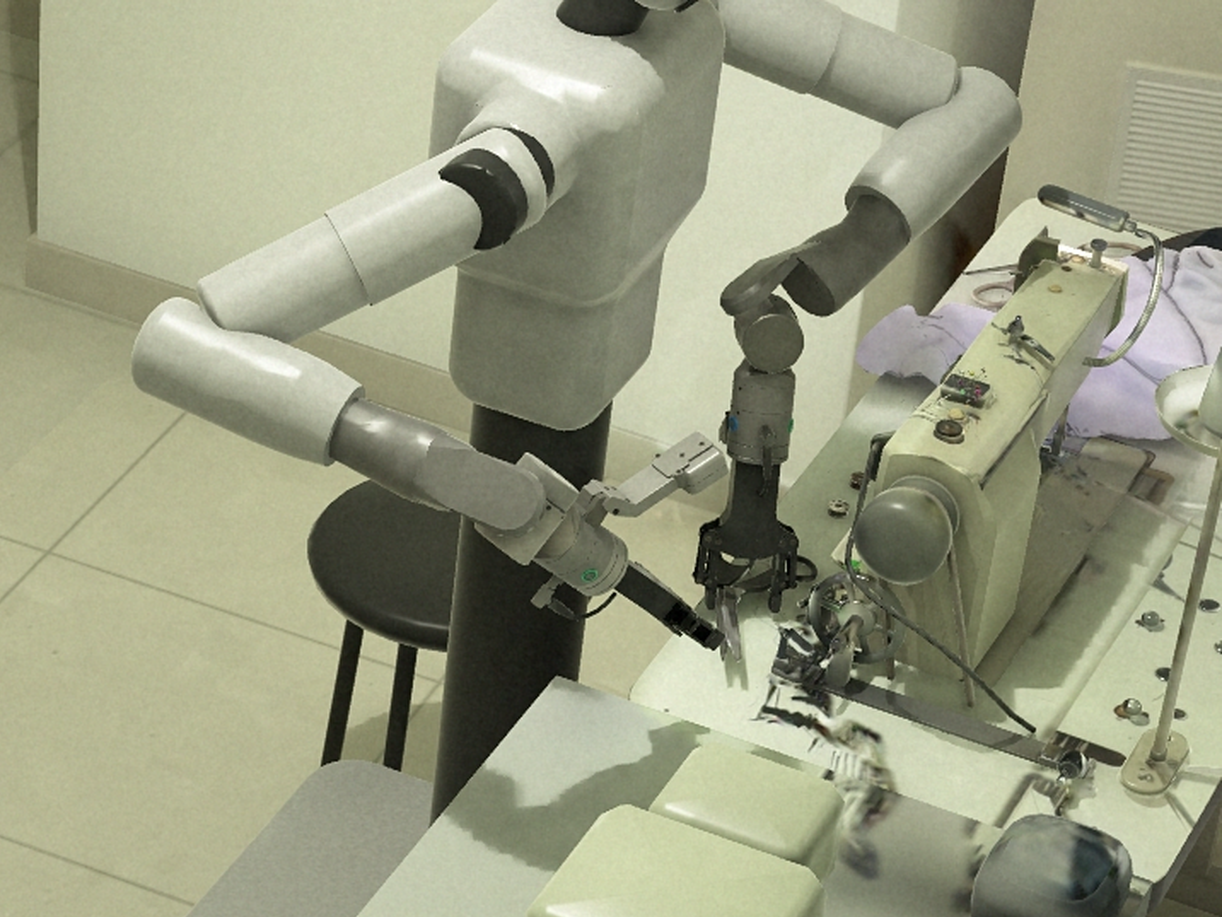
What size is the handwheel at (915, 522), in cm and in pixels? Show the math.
Actual size ≈ 10.2 cm
Edge pixels: (868, 570), (948, 490)
Size in pixels = sqrt((948 - 868)^2 + (570 - 490)^2) = 113 px
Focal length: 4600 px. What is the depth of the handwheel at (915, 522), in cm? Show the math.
Distance from the camera = focal length * actual size / size in pixels = 4600 * 10.2 / 113 = 415.2 cm
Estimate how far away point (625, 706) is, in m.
4.11
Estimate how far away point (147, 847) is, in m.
5.21
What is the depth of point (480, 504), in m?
3.80
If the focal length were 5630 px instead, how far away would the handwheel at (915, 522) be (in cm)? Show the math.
Distance from the camera = focal length * actual size / size in pixels = 5630 * 10.2 / 113 = 508.2 cm
